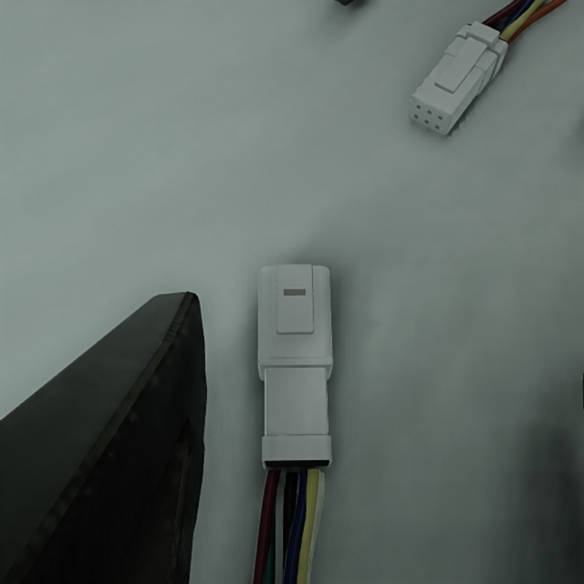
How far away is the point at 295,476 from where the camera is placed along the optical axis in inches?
3.44

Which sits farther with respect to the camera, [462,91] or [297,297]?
[462,91]

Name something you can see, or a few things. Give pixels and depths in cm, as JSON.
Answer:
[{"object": "multicolour socket cable", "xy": [301, 388], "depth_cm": 8.8}, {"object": "multicolour plug cable", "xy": [474, 70], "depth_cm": 11.3}]

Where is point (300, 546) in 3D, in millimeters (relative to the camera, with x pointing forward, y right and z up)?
(83, 1, -31)

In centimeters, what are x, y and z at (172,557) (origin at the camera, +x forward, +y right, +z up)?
(6.5, -1.1, -2.5)

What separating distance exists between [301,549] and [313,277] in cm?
3.5

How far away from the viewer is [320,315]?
91mm

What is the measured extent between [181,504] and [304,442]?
0.85 inches

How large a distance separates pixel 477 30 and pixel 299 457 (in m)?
0.077

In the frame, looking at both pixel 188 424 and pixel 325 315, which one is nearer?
pixel 188 424

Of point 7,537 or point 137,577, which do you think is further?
point 137,577

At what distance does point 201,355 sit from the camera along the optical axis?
78 mm

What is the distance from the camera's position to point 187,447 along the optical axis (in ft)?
0.228

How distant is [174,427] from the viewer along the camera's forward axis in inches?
2.40

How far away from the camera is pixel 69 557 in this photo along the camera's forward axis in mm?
35

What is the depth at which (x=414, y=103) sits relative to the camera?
111mm

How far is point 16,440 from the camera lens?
0.142ft
